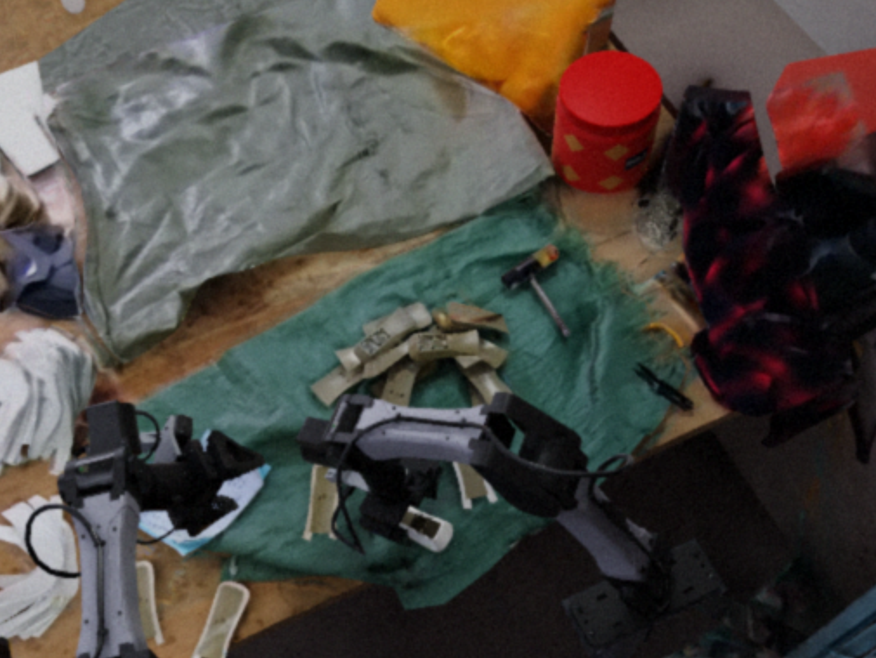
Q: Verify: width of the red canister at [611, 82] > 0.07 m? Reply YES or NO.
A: YES
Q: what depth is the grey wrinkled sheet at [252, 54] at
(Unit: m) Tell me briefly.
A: 1.96 m from the camera.
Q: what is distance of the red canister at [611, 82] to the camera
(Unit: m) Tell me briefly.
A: Maybe 1.60 m.
